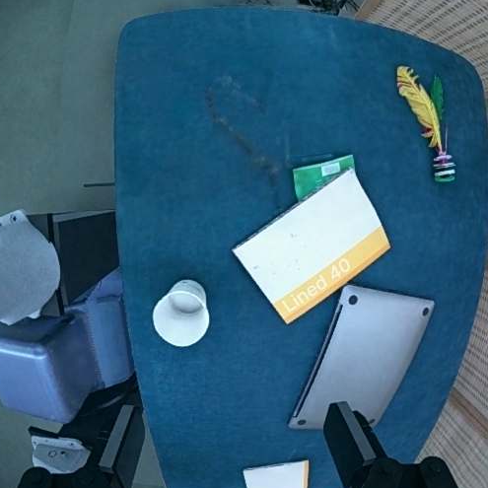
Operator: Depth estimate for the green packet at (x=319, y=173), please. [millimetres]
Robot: 371
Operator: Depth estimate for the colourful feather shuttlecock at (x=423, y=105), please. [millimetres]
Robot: 344
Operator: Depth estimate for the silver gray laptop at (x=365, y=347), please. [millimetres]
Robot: 420
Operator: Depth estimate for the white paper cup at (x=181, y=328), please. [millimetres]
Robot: 377
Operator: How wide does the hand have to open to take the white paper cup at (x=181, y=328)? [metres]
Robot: 0.081
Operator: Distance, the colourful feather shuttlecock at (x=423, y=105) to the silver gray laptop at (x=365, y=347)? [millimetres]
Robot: 422
